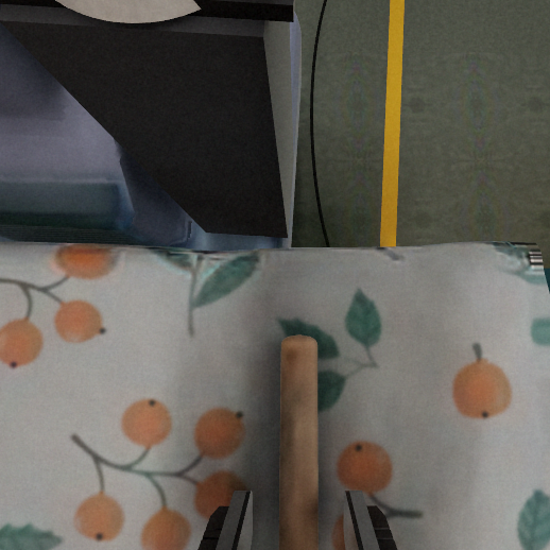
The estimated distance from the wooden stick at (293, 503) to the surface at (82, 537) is 9 cm.
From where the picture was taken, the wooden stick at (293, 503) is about 12 cm away.
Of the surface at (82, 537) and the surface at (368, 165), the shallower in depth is the surface at (82, 537).
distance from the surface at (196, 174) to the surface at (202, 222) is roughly 17 cm
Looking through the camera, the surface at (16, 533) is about 14 cm away.
